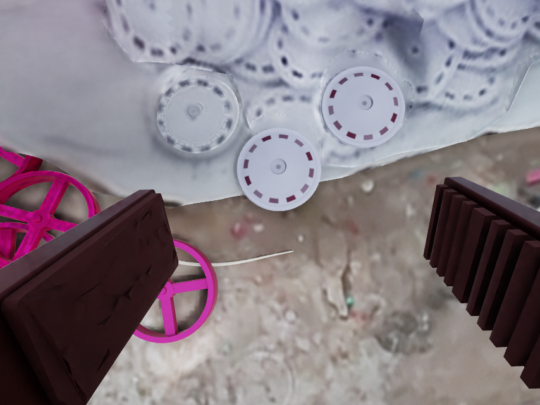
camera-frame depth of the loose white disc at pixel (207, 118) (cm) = 17.8
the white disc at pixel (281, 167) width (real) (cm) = 5.2
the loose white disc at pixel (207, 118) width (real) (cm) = 5.2
